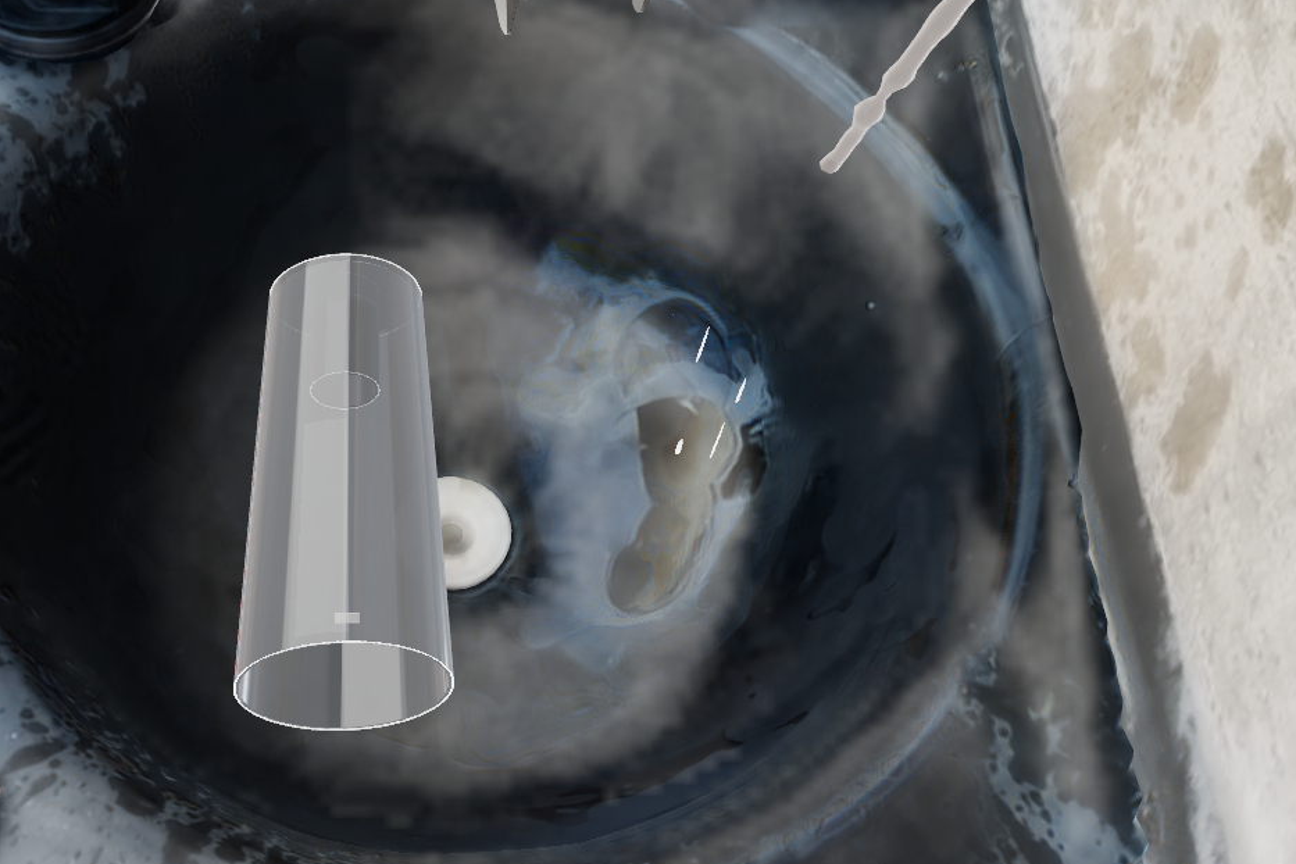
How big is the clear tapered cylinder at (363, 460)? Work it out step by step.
Actual size ~ 21.9 cm
Opposite edges: (339, 730), (382, 258)
Apparent size = sqrt((382 - 339)**2 + (730 - 258)**2) = 474 px
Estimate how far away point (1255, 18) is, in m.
0.599
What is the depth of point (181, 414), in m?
0.872
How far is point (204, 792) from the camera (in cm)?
66.4
